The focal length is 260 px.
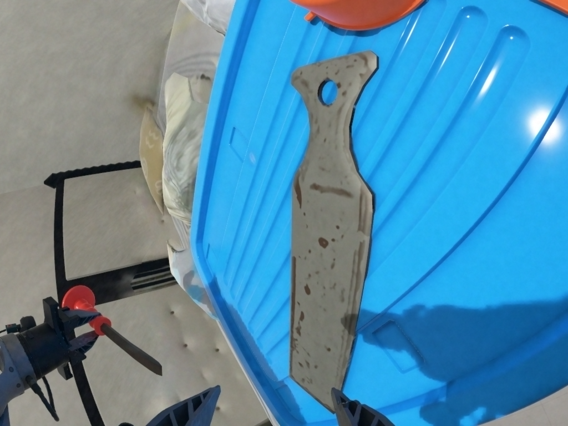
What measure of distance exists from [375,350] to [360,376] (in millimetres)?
46

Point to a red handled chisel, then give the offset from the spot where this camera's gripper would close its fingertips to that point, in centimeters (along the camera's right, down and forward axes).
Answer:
[100, 323], offset (-29.2, 8.1, 20.0)

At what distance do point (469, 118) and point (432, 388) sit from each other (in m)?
0.208

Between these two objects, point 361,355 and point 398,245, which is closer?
point 398,245

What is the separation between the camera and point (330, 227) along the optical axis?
0.702 feet

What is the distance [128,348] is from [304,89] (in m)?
0.405

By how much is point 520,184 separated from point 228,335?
516mm

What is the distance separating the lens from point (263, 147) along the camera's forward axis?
28.2 cm

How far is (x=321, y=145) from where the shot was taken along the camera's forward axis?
20.6 centimetres

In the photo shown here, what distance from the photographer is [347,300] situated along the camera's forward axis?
0.212 meters

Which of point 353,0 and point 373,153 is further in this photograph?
point 373,153

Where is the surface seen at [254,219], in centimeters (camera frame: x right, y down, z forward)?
(-3.6, 0.8, 32.1)

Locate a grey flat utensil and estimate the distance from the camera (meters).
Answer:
(317, 254), 0.233 meters

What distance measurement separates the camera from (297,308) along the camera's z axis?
0.895ft

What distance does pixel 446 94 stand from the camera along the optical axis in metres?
0.125

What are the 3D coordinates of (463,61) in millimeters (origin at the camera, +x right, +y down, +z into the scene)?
(107, -90, 110)

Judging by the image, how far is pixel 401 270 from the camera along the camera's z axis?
6.70 inches

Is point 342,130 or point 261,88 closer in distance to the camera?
point 342,130

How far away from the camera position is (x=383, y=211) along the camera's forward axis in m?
0.177
